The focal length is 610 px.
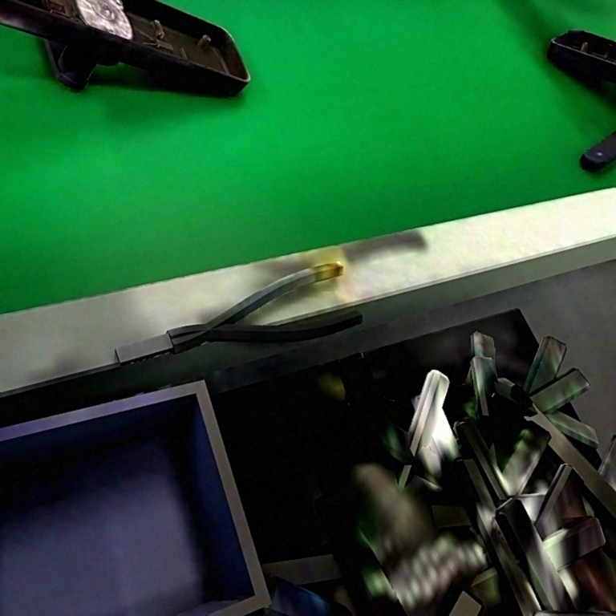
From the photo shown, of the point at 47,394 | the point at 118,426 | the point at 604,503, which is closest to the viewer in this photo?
the point at 118,426

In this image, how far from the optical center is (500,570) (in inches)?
13.39

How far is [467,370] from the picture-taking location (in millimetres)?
468

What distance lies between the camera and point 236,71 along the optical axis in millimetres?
516

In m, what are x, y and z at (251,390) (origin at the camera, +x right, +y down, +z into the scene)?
(-0.037, 0.054, 0.406)

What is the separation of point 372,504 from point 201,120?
32.2cm

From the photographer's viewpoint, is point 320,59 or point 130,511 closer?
point 130,511

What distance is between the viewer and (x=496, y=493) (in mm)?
368

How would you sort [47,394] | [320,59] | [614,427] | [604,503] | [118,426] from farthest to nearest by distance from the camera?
1. [614,427]
2. [320,59]
3. [604,503]
4. [47,394]
5. [118,426]

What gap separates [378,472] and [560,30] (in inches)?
24.43

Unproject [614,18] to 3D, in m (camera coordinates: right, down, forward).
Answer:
(0.395, -0.373, 0.790)

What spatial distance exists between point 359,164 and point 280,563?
332 millimetres

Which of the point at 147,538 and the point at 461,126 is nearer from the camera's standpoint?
the point at 147,538

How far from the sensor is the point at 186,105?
1.625 feet

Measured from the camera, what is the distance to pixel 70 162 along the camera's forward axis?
438 mm

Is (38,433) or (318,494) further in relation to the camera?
(318,494)

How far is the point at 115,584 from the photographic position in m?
0.33

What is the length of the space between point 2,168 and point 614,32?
28.98 inches

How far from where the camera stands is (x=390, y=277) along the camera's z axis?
44.9cm

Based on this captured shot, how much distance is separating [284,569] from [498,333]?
262 millimetres

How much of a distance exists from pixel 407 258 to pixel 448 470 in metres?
0.16

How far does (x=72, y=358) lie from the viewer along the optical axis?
351 mm

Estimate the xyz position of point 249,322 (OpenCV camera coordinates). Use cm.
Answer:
(-3.8, 0.9, 39.7)
